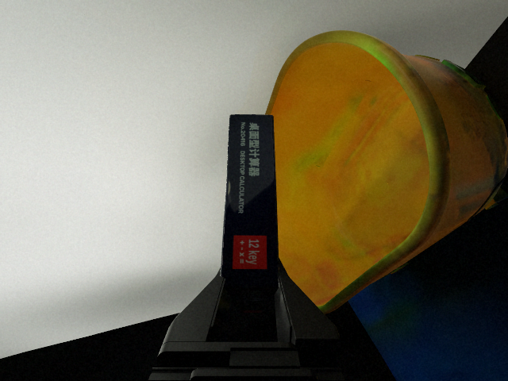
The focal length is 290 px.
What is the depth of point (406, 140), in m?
0.34
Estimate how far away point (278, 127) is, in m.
0.36
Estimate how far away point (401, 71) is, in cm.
18.5
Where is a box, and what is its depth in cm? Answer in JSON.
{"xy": [258, 193], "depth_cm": 20.4}
